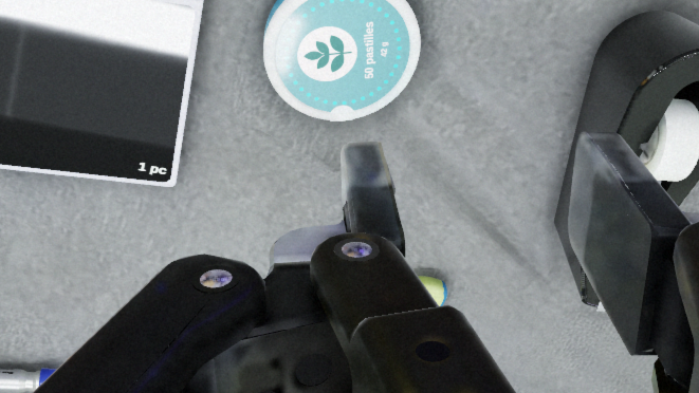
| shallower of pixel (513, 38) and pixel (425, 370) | pixel (425, 370) |
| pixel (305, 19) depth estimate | 45.5 cm |
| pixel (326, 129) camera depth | 51.5 cm |
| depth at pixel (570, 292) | 60.9 cm |
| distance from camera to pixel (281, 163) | 52.2 cm |
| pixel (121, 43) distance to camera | 45.1 cm |
